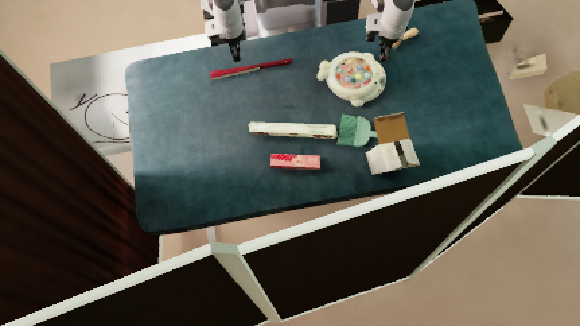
### How far off is the small green brush located at (354, 129) from whoever took this picture? Tell me briefly.
Estimated at 2.2 meters.

### Looking at this photo, what's the depth of the open cardboard box located at (390, 128)? Tell me briefly.
I'd estimate 2.1 meters.

### Say the depth of the surface at (167, 107). Tell me briefly.
Estimated at 2.3 meters.

### Give the depth of the folding screen located at (15, 259) relative to the camera. Tell me briefly.
I'd estimate 1.4 meters.

